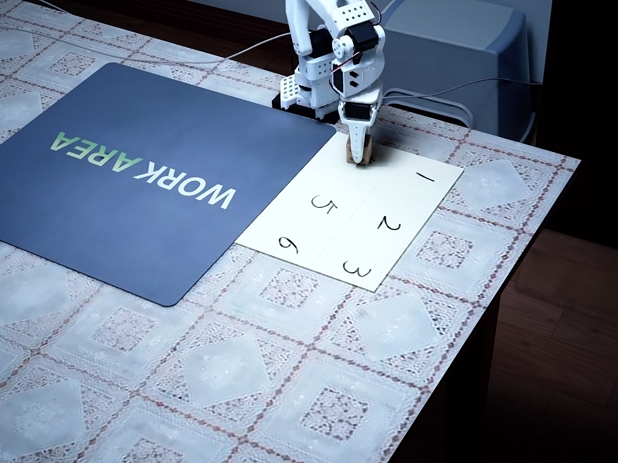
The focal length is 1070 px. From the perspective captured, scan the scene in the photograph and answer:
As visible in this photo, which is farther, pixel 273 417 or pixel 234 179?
pixel 234 179

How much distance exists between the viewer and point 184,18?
3.167 m

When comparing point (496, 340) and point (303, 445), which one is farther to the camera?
point (496, 340)

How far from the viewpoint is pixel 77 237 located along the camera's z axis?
1319 millimetres

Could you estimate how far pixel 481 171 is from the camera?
1.389 m

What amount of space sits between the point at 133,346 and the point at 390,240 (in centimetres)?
33.2

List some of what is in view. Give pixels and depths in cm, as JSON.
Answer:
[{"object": "dark blue mat", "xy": [157, 206], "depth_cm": 135.8}, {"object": "numbered paper sheet", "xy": [368, 205], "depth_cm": 134.2}]

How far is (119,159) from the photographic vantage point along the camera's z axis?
143.7 cm

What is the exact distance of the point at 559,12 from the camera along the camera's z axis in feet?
6.803

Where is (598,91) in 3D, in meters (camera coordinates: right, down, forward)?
(0.578, -0.279, 2.137)

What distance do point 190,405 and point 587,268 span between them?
1.428m

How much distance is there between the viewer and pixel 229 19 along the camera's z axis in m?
3.093

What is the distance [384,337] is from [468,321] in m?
0.096

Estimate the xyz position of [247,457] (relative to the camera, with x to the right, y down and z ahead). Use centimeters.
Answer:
(-6.0, 22.3, 105.6)

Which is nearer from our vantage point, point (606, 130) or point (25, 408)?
point (25, 408)

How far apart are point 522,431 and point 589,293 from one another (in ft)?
1.358

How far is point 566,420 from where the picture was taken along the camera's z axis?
201.9cm

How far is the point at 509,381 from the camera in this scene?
2.098 m
